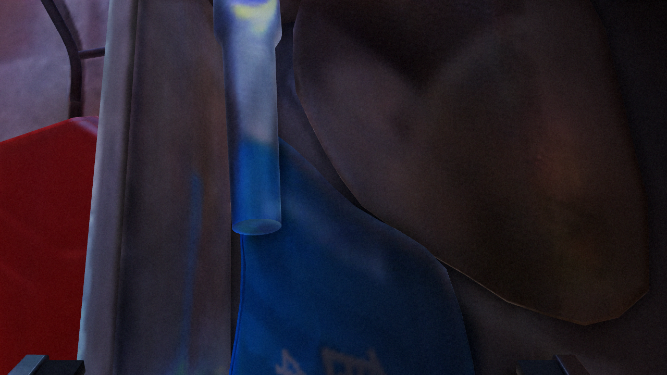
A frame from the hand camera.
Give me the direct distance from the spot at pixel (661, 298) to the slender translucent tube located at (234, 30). about 0.187 m
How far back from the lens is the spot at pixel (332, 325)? about 0.177 m
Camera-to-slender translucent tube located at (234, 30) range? about 0.193 m
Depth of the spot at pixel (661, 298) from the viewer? about 0.199 m
